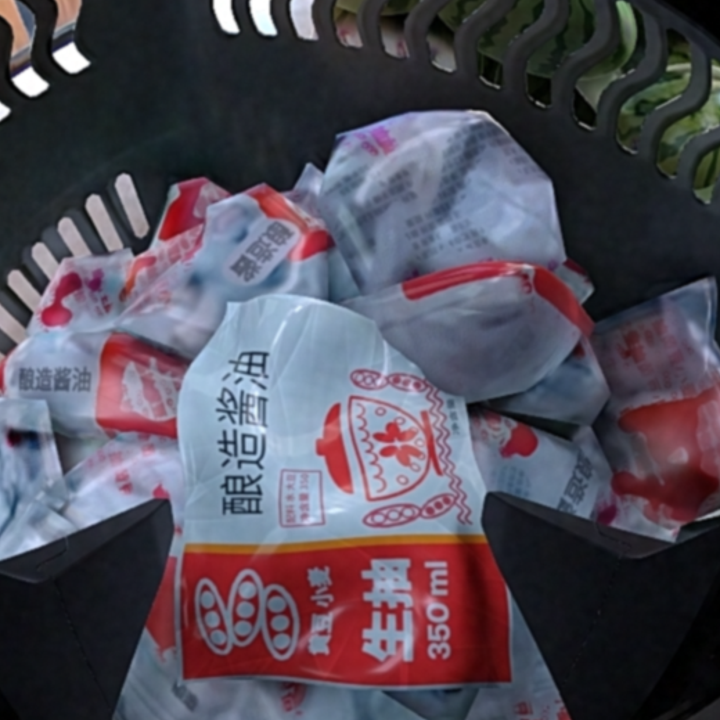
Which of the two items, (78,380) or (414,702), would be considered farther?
(78,380)

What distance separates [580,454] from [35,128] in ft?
1.061

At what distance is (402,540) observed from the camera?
0.359ft

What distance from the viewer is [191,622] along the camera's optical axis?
105 mm

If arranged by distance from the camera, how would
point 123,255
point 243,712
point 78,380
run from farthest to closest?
point 123,255, point 78,380, point 243,712

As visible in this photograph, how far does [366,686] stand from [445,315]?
0.393ft

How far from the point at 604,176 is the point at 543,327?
90mm

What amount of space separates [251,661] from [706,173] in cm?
45.4

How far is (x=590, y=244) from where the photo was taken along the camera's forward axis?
189 mm

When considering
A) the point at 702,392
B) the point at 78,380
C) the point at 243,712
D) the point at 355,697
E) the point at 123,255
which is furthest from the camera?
the point at 123,255

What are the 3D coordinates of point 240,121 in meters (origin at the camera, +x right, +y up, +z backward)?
(-0.064, 0.139, -0.208)

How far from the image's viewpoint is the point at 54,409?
0.175 meters

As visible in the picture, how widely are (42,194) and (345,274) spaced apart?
177 millimetres

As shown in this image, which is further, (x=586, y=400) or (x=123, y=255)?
(x=123, y=255)

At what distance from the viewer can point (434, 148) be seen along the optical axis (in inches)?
5.83

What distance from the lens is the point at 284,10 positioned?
14.7 cm

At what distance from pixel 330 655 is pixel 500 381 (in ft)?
0.361

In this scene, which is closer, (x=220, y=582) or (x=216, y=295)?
(x=220, y=582)

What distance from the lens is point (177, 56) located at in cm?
17.4

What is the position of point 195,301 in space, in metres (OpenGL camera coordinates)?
(-0.074, 0.028, -0.178)

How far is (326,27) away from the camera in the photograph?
15.0 centimetres

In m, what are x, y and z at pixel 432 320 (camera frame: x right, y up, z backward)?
(0.025, 0.014, -0.144)

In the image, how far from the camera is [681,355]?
160mm
